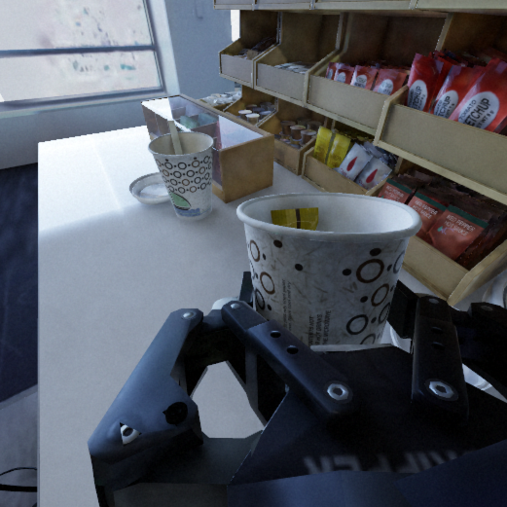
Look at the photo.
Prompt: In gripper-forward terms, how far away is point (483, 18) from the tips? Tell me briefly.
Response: Point (483, 18) is 0.180 metres ahead.

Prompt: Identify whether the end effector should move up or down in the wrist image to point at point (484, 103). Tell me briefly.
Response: Up, in the camera frame.

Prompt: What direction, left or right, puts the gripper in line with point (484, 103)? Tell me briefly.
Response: I'm going with right.

